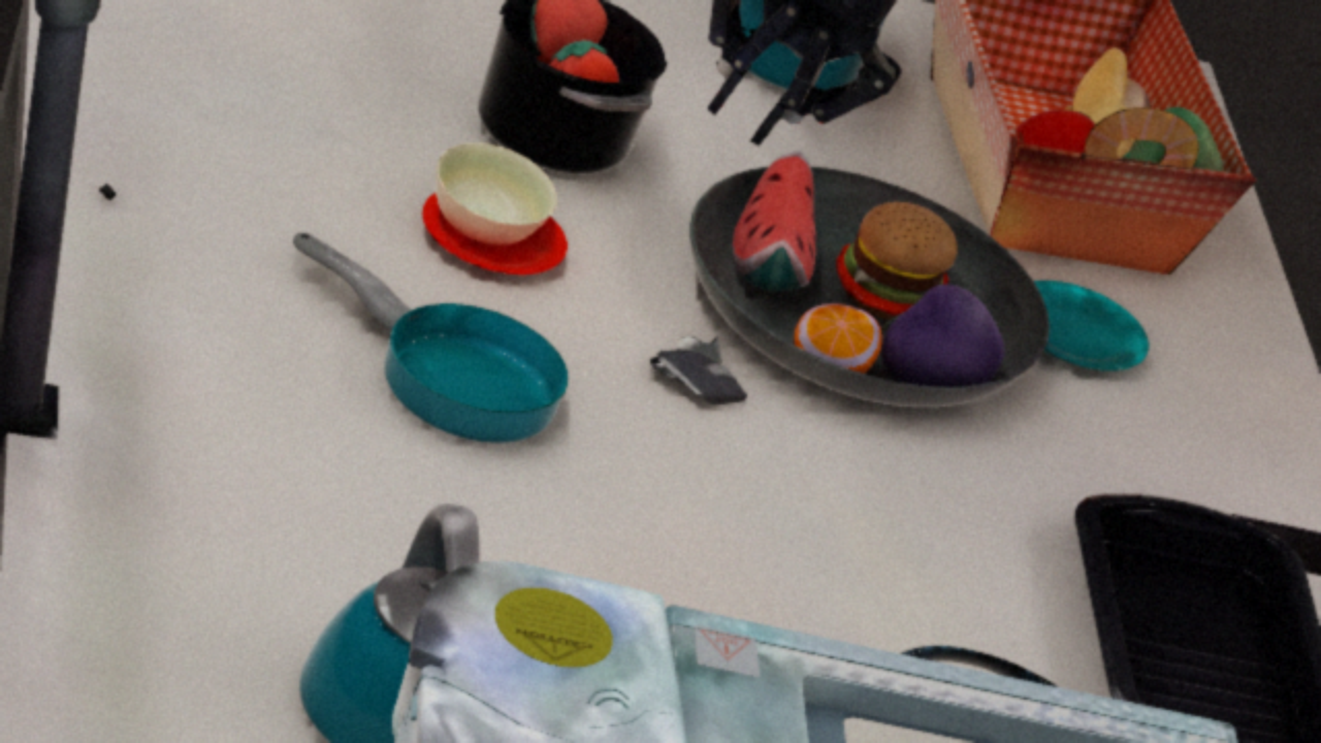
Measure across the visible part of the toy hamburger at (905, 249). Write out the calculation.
True size ~ 8.0 cm
Edge pixels: (854, 301), (938, 217)
Size in pixels = sqrt((938 - 854)**2 + (301 - 217)**2) = 119 px
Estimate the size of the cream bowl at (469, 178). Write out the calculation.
True size ~ 7.9 cm
Edge pixels: (435, 166), (544, 221)
Size in pixels = sqrt((544 - 435)**2 + (221 - 166)**2) = 122 px
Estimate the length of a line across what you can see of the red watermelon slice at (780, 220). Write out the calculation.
True size ~ 5.1 cm
Edge pixels: (738, 220), (815, 220)
Size in pixels = 815 - 738 = 77 px
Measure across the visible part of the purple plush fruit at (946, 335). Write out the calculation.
True size ~ 7.5 cm
Edge pixels: (885, 335), (1001, 335)
Size in pixels = 1001 - 885 = 116 px
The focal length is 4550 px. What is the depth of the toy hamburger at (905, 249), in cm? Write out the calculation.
Depth = focal length * true size / size in pixels = 4550 * 8.0 / 119 = 305.9 cm
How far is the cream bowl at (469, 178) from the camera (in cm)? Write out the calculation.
Depth = focal length * true size / size in pixels = 4550 * 7.9 / 122 = 294.6 cm
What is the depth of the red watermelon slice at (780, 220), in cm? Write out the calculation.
Depth = focal length * true size / size in pixels = 4550 * 5.1 / 77 = 301.4 cm
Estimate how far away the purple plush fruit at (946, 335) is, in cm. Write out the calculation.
Depth = focal length * true size / size in pixels = 4550 * 7.5 / 116 = 294.2 cm
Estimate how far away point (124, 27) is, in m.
3.056
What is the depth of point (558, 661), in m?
2.270
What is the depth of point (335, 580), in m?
2.626
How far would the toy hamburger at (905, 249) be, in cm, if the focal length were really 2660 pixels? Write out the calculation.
Depth = focal length * true size / size in pixels = 2660 * 8.0 / 119 = 178.8 cm
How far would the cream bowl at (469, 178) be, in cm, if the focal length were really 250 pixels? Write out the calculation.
Depth = focal length * true size / size in pixels = 250 * 7.9 / 122 = 16.2 cm
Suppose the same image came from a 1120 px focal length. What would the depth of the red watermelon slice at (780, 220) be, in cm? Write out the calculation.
Depth = focal length * true size / size in pixels = 1120 * 5.1 / 77 = 74.2 cm
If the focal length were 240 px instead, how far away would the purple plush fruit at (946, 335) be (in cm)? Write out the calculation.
Depth = focal length * true size / size in pixels = 240 * 7.5 / 116 = 15.5 cm
